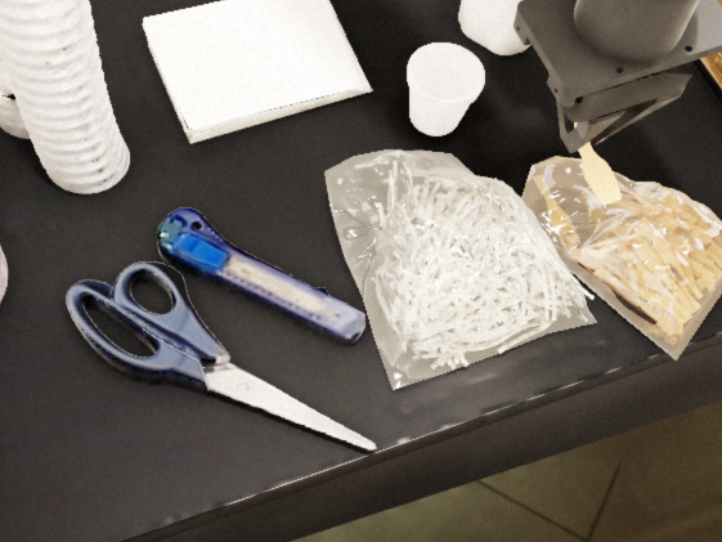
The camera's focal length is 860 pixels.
Which one is more in the foreground, the spot at pixel x=134, y=419 or the spot at pixel x=139, y=197? -> the spot at pixel x=134, y=419
Give the depth of the small wooden utensil at x=609, y=192 relative to the camera. A rough figure will do. Say it as you would aloud. -> fifty-four centimetres
Which is the closer of the two, the spot at pixel x=162, y=452 or the spot at pixel x=317, y=201? -> the spot at pixel x=162, y=452
What distance separates the spot at pixel x=586, y=39 from the camera? A rough figure will do. Say it as you would aloud. -> forty-six centimetres
